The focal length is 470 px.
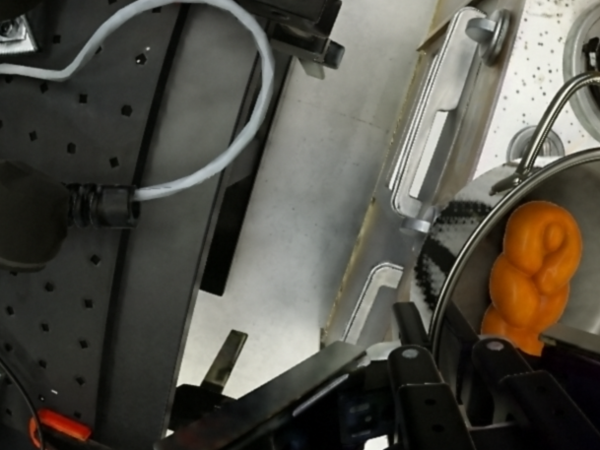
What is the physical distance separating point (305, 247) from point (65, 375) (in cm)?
73.2

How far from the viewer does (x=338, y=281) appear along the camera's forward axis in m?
0.965

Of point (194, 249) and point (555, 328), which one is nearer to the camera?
point (555, 328)

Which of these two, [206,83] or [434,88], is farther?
[434,88]

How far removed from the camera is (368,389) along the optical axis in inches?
4.42

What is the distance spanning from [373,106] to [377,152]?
90mm

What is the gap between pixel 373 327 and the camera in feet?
1.829

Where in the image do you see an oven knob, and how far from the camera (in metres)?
(487,28), 0.359 metres

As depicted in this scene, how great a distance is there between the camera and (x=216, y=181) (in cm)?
22.4

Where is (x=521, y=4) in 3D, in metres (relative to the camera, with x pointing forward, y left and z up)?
(0.330, -0.183, 0.181)

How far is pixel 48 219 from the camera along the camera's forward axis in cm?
7.3

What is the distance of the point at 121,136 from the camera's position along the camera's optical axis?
210 millimetres

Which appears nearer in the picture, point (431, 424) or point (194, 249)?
point (431, 424)

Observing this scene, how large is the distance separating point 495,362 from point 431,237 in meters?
0.078

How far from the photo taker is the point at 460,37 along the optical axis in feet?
1.486

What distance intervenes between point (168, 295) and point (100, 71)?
0.386 feet

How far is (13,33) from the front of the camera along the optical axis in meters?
0.192

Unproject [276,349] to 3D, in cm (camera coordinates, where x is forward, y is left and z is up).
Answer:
(100.3, 5.2, -27.0)
